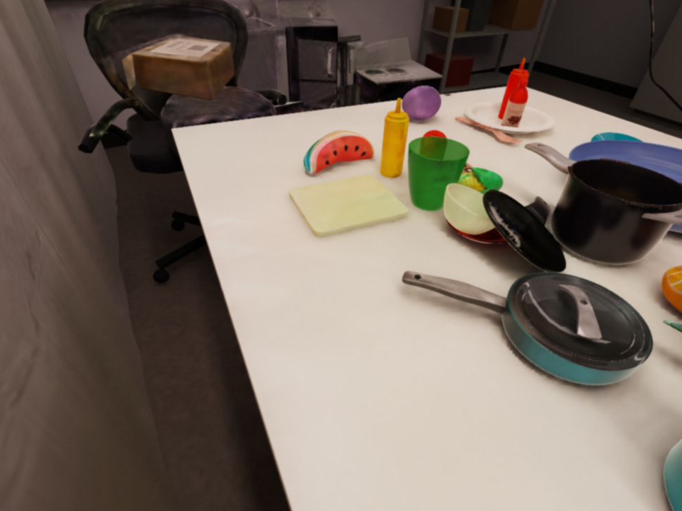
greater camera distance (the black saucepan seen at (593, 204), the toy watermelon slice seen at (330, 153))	the toy watermelon slice
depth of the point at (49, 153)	0.952 m
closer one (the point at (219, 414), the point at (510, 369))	the point at (510, 369)
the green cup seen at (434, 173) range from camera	0.456 m
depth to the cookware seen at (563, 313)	0.331 m
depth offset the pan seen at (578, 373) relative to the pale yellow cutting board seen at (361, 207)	-0.207 m
